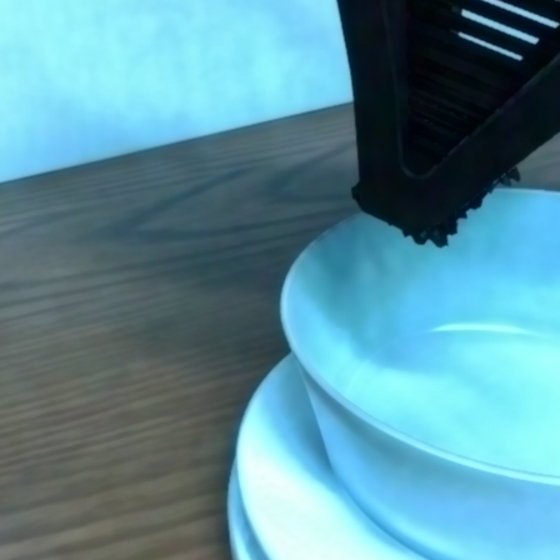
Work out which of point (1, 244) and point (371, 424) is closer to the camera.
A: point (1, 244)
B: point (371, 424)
B
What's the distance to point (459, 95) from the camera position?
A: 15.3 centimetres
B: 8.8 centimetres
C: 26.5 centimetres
A
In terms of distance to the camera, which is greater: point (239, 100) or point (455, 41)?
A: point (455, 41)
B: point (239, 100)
B
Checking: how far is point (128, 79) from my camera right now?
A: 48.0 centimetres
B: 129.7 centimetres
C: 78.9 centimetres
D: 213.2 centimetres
A
